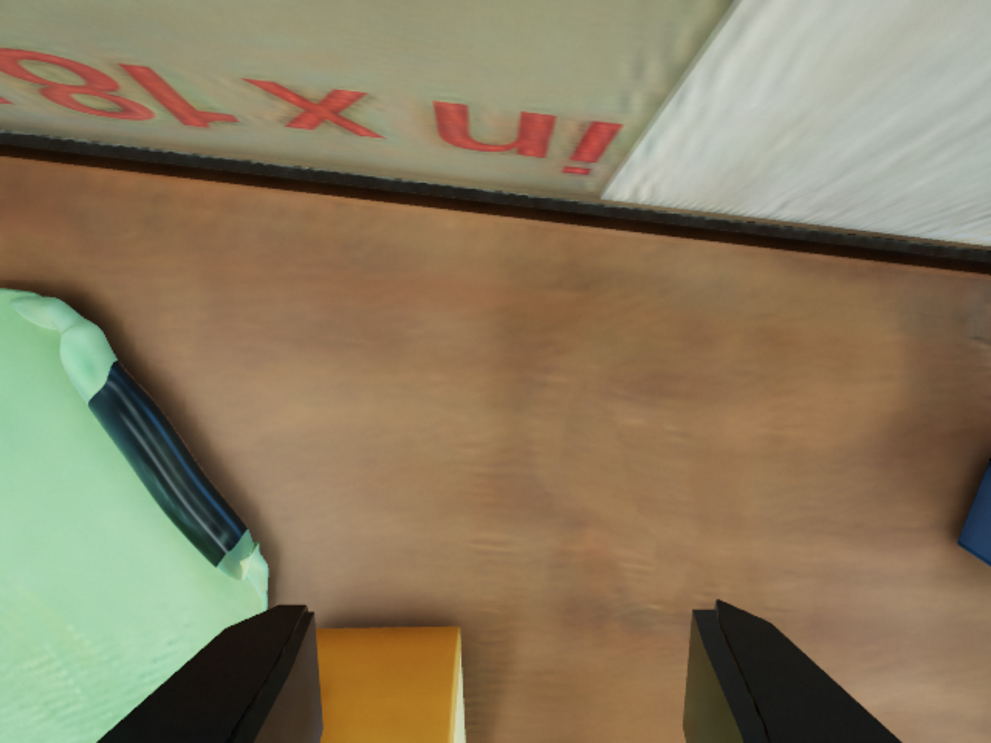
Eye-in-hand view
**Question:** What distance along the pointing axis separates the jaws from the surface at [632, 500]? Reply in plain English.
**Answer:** Approx. 6.2cm.

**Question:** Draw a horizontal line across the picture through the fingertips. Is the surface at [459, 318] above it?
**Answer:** Yes.

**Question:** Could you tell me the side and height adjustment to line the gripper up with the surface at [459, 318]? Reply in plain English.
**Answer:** That's 0.9cm to the left and 3.7cm up.

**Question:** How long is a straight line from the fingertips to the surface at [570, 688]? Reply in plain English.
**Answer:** Approximately 8.0cm.

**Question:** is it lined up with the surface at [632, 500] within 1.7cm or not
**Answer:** no

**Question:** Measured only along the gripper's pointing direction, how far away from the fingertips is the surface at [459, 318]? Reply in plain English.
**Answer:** About 6.8cm.

